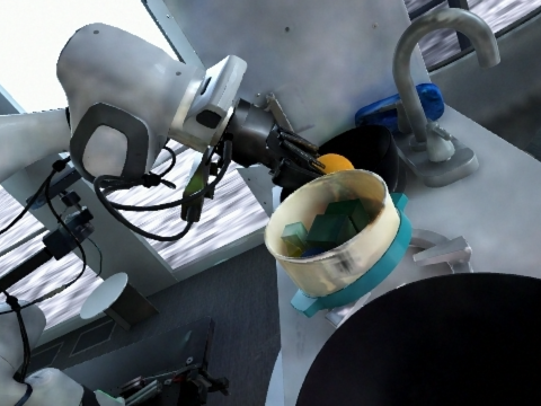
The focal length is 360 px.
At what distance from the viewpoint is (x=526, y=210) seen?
1.084 feet

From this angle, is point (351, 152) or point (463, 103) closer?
point (351, 152)

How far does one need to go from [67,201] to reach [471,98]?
135.8 centimetres

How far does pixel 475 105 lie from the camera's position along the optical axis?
129.4 cm

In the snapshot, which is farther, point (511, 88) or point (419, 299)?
point (511, 88)

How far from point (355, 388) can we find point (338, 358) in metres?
0.022

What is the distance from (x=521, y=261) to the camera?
0.969 ft

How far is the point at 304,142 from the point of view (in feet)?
1.535

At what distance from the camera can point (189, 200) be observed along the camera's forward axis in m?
0.303

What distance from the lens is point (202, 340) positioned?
3.264ft

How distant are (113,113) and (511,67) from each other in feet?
4.409

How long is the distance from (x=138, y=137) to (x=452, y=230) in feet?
1.109

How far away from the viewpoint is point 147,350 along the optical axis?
1.083 m

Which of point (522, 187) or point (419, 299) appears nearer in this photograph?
point (419, 299)

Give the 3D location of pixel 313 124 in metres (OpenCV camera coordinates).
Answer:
(0.069, -0.126, 0.574)

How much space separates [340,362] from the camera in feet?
0.720

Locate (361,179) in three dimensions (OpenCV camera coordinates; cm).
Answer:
(9.2, -2.3, 36.4)

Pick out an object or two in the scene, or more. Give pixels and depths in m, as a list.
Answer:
- teal ring [395,253]: 0.302 m
- cream pot [316,273]: 0.302 m
